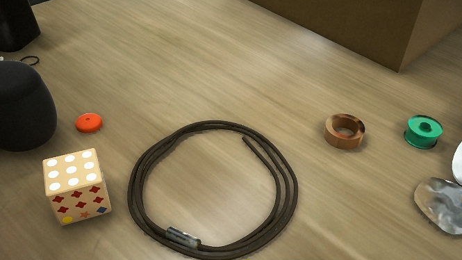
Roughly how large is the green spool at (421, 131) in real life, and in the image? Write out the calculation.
Real size ~ 4.1 cm
Edges: (408, 126), (436, 137)
Size in pixels = sqrt((436 - 408)**2 + (137 - 126)**2) = 30 px
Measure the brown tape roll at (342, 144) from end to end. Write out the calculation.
Real size ~ 5.5 cm
Edges: (325, 126), (363, 136)
Size in pixels = sqrt((363 - 325)**2 + (136 - 126)**2) = 39 px
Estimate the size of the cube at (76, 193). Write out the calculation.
Real size ~ 7.7 cm
Edges: (67, 154), (83, 219)
Size in pixels = sqrt((83 - 67)**2 + (219 - 154)**2) = 67 px
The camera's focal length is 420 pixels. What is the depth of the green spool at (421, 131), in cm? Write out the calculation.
Depth = focal length * real size / size in pixels = 420 * 4.1 / 30 = 57.4 cm
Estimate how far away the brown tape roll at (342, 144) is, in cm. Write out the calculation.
Depth = focal length * real size / size in pixels = 420 * 5.5 / 39 = 59.2 cm
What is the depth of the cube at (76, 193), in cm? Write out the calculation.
Depth = focal length * real size / size in pixels = 420 * 7.7 / 67 = 48.3 cm
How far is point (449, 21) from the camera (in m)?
0.821
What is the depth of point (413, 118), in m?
0.615
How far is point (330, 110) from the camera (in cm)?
65.8
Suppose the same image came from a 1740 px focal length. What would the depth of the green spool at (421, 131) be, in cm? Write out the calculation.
Depth = focal length * real size / size in pixels = 1740 * 4.1 / 30 = 237.8 cm
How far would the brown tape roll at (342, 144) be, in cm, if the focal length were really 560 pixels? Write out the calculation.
Depth = focal length * real size / size in pixels = 560 * 5.5 / 39 = 79.0 cm
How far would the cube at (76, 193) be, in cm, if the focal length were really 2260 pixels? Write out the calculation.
Depth = focal length * real size / size in pixels = 2260 * 7.7 / 67 = 259.7 cm
